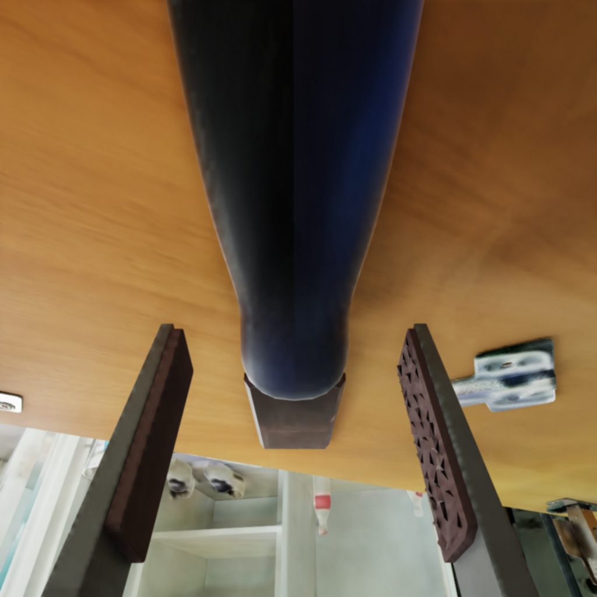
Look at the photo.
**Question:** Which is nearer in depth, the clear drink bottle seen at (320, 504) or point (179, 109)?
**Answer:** The nearer one is point (179, 109).

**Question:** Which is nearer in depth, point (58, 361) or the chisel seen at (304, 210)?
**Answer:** The nearer one is the chisel seen at (304, 210).

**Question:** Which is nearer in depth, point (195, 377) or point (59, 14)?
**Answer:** The nearer one is point (59, 14).

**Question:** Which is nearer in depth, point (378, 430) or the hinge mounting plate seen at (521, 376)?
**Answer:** The nearer one is the hinge mounting plate seen at (521, 376).

